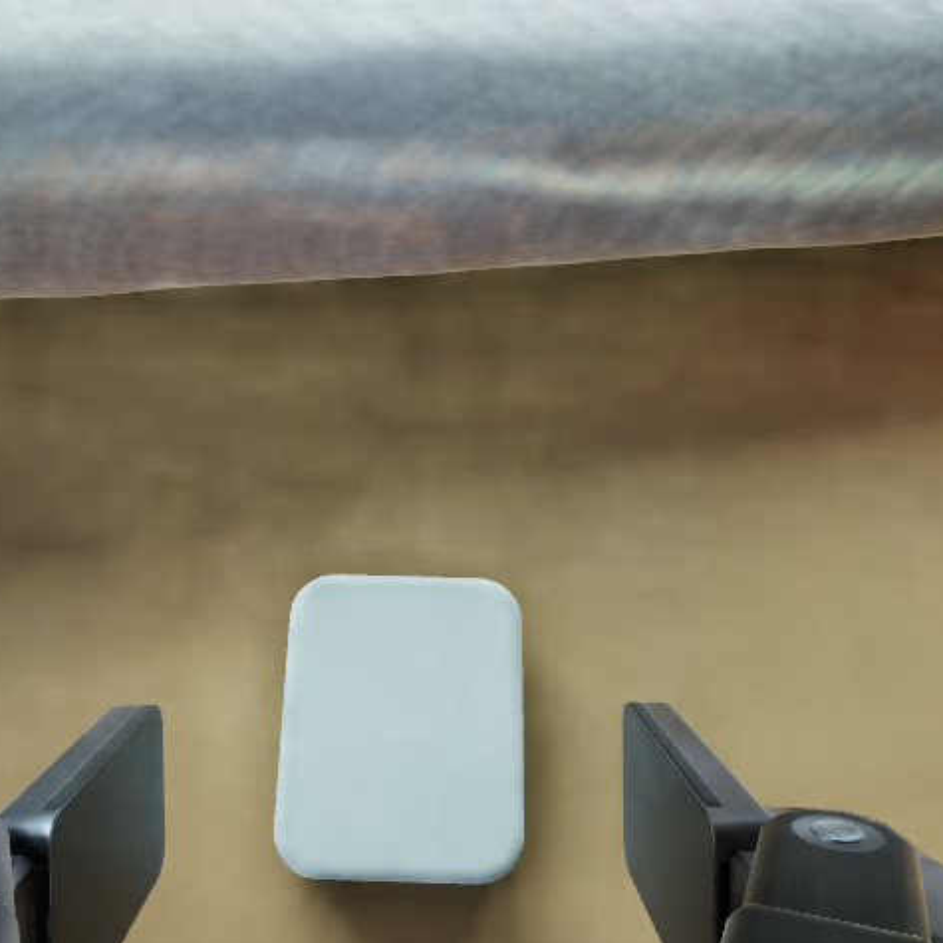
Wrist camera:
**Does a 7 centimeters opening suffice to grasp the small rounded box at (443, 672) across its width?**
Yep.

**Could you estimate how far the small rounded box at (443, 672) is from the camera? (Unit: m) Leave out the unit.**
0.172

